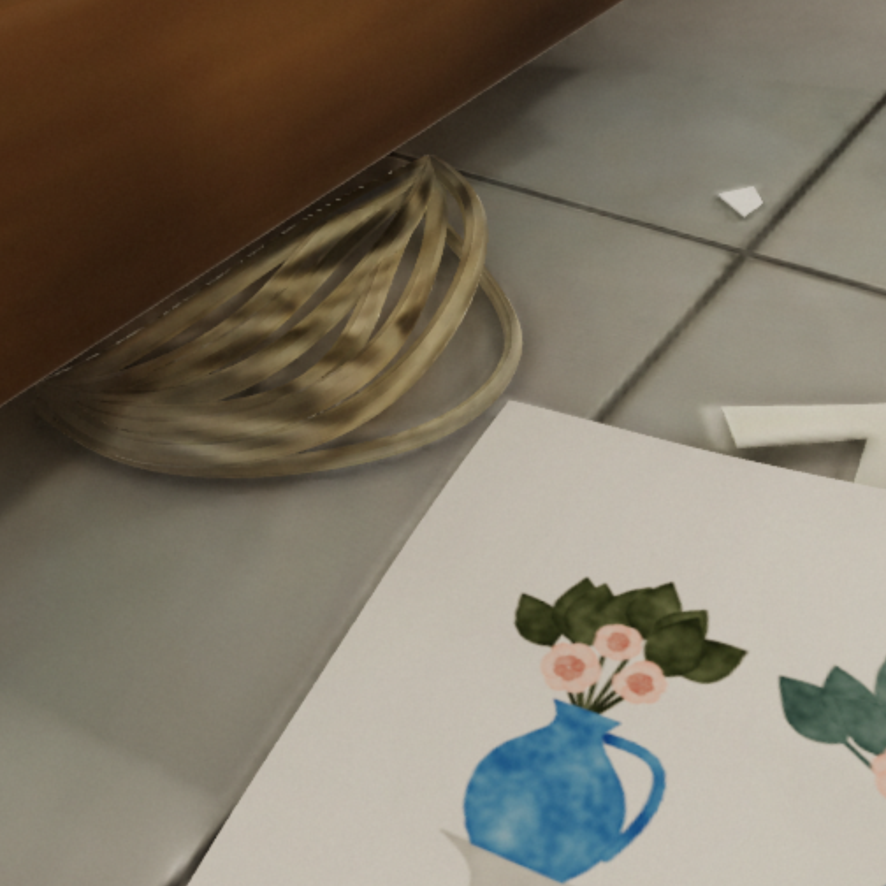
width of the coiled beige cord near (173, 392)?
12.4 cm.
